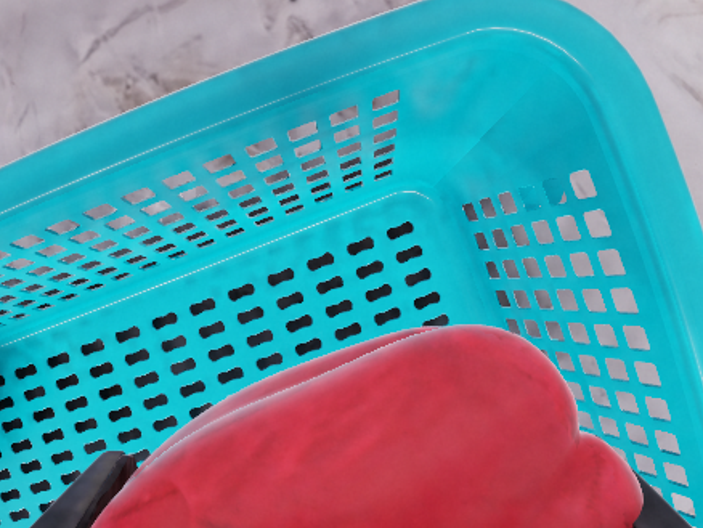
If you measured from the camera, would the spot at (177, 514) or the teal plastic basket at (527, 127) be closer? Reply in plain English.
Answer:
Of the spot at (177, 514) and the teal plastic basket at (527, 127), the shallower in depth is the spot at (177, 514).
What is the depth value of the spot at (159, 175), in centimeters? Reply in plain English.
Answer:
The z-distance from the camera to the spot at (159, 175) is 15.2 cm.
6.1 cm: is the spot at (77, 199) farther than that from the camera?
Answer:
yep
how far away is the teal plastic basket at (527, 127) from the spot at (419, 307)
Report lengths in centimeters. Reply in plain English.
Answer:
The real-world distance between the spot at (419, 307) and the teal plastic basket at (527, 127) is approximately 9.6 cm.
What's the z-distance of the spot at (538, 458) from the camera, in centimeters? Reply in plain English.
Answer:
From the viewpoint of this photo, the spot at (538, 458) is 7.4 cm away.
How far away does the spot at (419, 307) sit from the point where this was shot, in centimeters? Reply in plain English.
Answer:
The camera sees the spot at (419, 307) at a depth of 25.3 cm.
